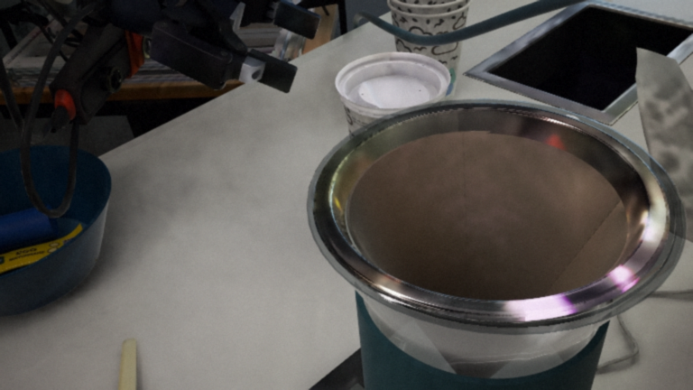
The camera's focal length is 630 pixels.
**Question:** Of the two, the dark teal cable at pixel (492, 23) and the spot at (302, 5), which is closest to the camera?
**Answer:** The dark teal cable at pixel (492, 23).

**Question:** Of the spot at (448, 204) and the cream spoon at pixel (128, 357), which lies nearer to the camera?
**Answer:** The spot at (448, 204).

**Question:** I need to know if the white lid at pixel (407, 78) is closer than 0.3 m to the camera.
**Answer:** No.

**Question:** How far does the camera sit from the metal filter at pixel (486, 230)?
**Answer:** 0.246 m.

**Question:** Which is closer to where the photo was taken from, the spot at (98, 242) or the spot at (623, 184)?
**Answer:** The spot at (623, 184).

